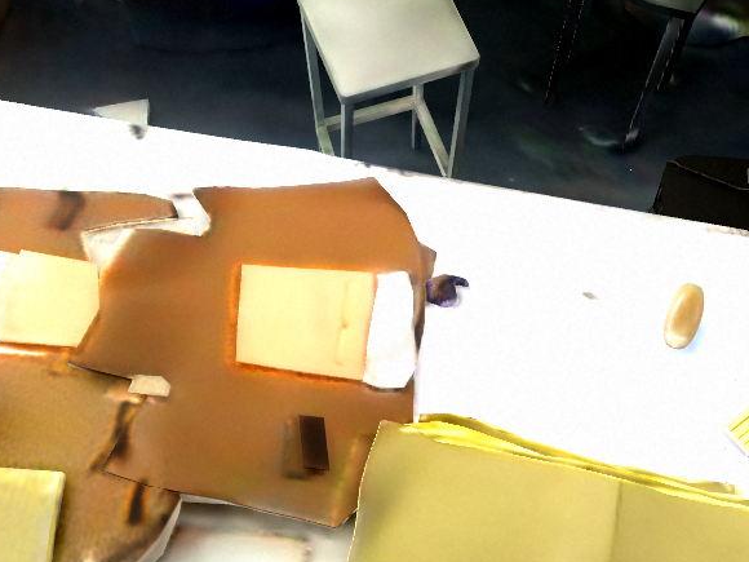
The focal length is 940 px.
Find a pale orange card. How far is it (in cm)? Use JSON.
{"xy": [296, 326], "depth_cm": 142.7}
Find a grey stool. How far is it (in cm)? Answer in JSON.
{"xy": [351, 40], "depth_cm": 197.9}
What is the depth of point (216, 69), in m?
2.732
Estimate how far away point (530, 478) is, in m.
1.309
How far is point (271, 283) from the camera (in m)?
1.470
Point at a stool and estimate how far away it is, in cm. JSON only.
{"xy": [678, 10], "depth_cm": 215.2}
